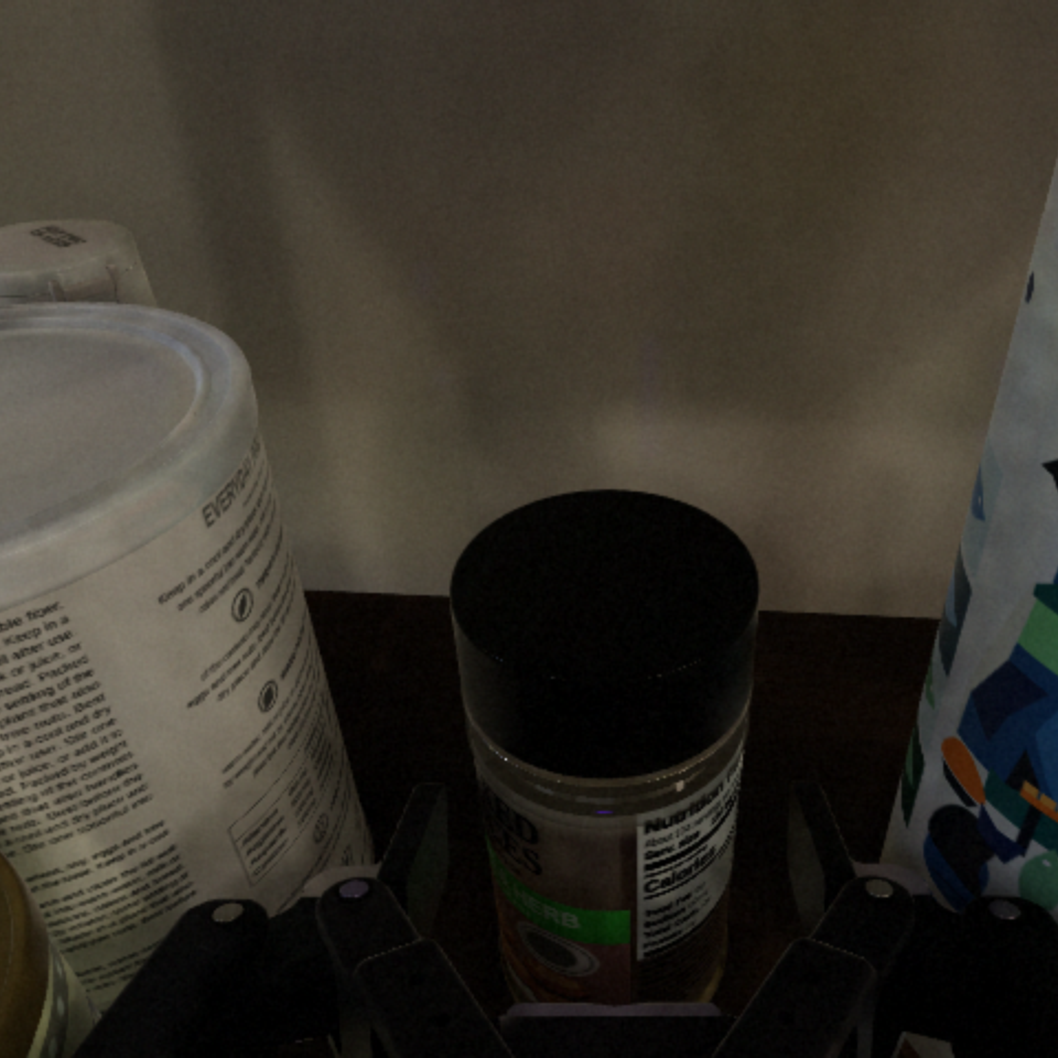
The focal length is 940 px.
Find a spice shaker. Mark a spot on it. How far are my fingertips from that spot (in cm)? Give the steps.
Where the fingertips would meet: pixel (618, 803), depth ≈ 20.8 cm
Spice shaker: pixel (591, 869), depth ≈ 17.0 cm
Ahead = object depth − fingertip depth = 17.0 − 20.8 = -3.8 cm
Right of the fingertips ≈ -0.5 cm
Down from the fingertips ≈ 0.1 cm
Straight-line distance = √(ahead² + right² + down²) = √((-3.8)² + (-0.5)² + 0.1²) = 3.8 cm
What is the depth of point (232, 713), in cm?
17.1
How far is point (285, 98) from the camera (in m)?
0.35
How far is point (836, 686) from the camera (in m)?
0.30
